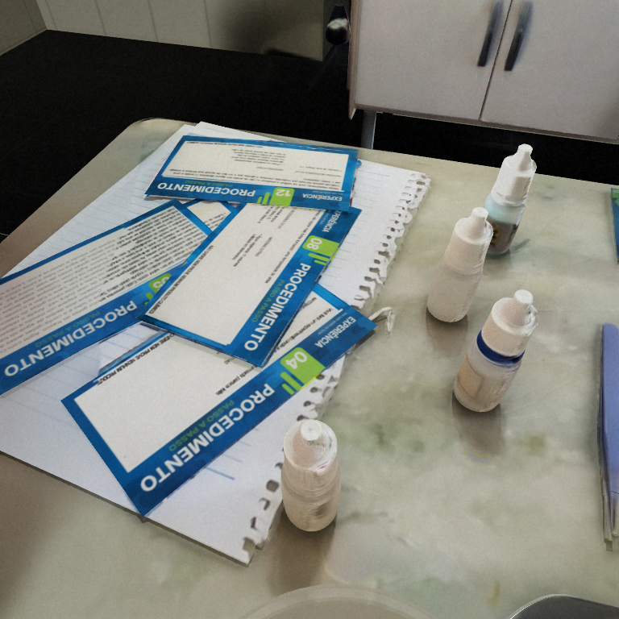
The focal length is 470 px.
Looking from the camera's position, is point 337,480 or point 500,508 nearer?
point 337,480

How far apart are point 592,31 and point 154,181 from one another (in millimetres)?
1352

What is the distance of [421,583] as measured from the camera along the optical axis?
6.80 inches

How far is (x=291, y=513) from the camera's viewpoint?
0.571 feet

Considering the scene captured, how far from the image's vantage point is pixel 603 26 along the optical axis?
1.190 metres

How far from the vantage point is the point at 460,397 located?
0.217 m

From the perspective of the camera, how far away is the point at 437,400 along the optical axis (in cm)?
22.3

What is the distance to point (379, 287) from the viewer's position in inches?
10.60

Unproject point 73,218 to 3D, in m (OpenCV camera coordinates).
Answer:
(-0.155, -0.060, 0.312)

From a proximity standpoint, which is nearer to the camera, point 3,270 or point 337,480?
point 337,480

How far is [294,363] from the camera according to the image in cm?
23.3

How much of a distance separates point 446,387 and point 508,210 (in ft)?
0.358

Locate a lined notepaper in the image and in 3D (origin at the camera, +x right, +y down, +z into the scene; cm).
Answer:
[243, 514], at (-2.6, 8.1, 18.7)

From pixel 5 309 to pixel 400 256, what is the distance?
22.4 cm

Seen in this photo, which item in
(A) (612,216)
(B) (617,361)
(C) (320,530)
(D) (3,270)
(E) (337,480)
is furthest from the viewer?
(A) (612,216)

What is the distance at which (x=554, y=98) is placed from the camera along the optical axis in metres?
1.341

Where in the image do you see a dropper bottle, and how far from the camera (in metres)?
[479,394], 0.206 metres

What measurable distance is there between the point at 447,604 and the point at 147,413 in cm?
14.3

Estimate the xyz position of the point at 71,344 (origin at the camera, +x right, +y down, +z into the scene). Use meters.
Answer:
(-0.120, 0.018, 0.239)

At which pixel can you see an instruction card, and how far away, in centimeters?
(276, 264), 27.6 centimeters
